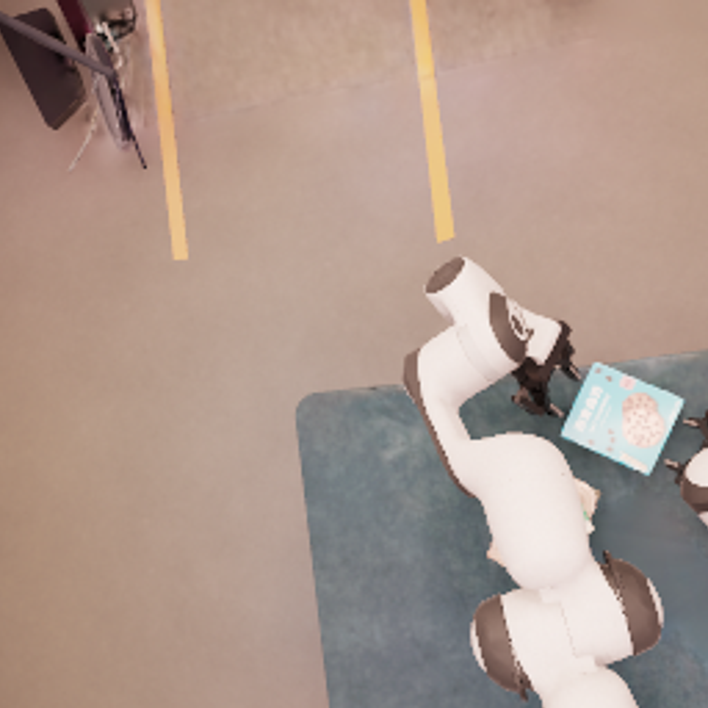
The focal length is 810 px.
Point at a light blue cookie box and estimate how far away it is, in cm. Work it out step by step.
Pixel: (604, 407)
Endpoints: (578, 397), (666, 438)
Size in pixels = √((666 - 578)² + (438 - 397)²) = 97 px
Physical size ≈ 15.3 cm
Depth = focal length × physical size / size in pixels = 810 × 15.3 / 97 = 127.8 cm
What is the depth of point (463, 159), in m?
2.200
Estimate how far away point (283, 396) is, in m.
2.275
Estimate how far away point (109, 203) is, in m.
2.440
